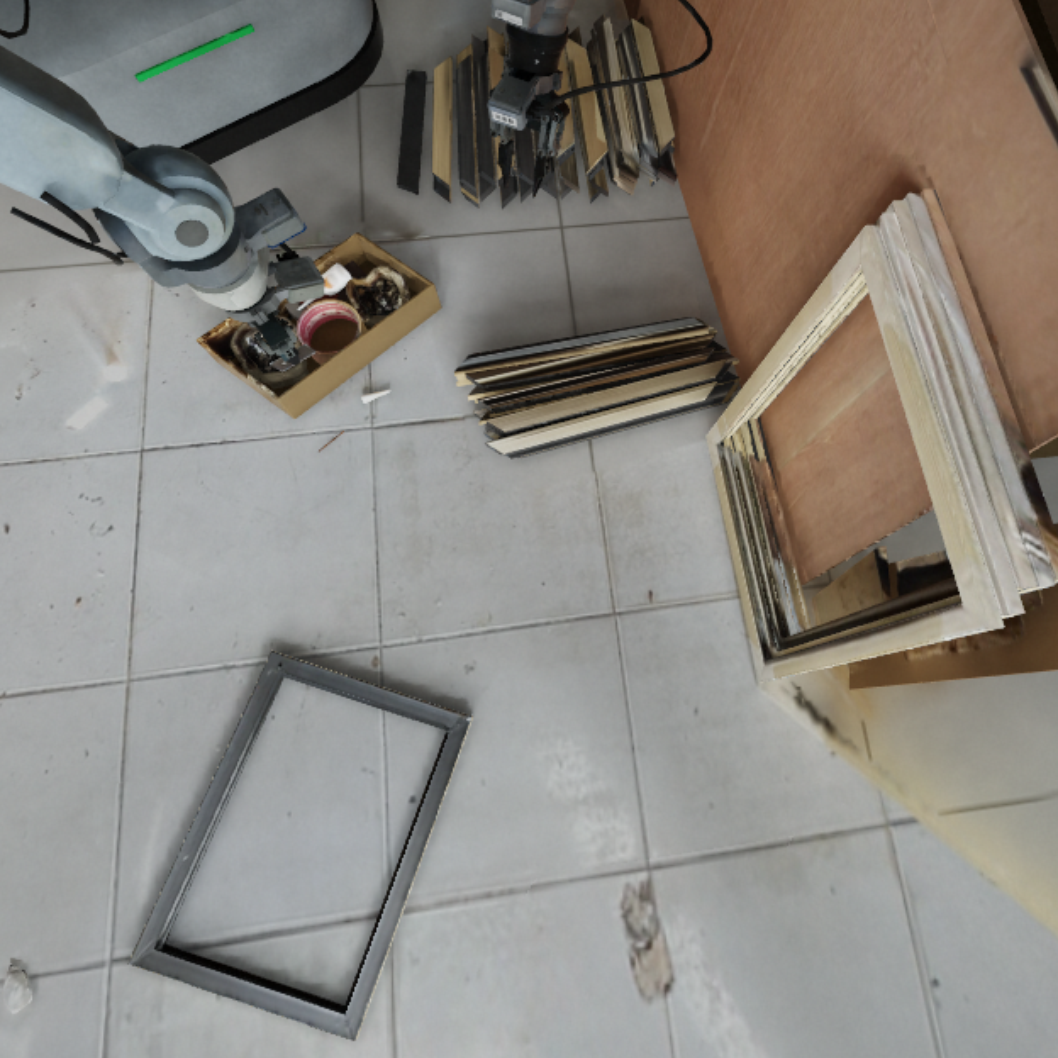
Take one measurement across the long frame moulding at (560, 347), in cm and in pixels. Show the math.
True size ≈ 34.4 cm
Edge pixels: (459, 365), (703, 323)
Size in the image = √((703 − 459)² + (365 − 323)²) = 248 px
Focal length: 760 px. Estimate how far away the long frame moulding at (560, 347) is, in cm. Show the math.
Depth = focal length × true size / size in the image = 760 × 34.4 / 248 = 105.4 cm
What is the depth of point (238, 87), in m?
1.046
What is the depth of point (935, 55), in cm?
62.5
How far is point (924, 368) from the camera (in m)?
0.605
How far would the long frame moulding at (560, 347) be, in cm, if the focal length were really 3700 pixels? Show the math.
Depth = focal length × true size / size in the image = 3700 × 34.4 / 248 = 513.2 cm
